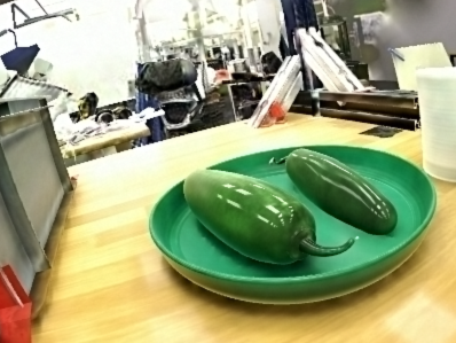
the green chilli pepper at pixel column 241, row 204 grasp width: 0.039 meters.
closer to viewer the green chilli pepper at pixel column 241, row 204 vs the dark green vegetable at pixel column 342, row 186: The green chilli pepper.
